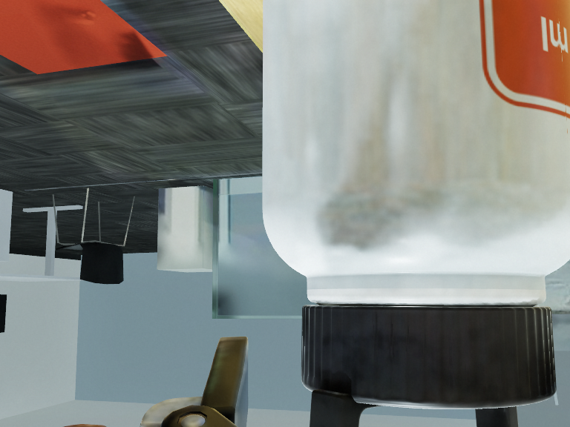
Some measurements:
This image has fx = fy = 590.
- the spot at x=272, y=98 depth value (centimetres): 15.8
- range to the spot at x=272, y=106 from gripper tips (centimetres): 7.7
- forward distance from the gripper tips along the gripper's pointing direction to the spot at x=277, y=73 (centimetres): 0.5
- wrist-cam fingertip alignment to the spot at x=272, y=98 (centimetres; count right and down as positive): [-3.7, -6.9]
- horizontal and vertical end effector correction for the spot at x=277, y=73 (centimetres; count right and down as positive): [-3.5, -7.6]
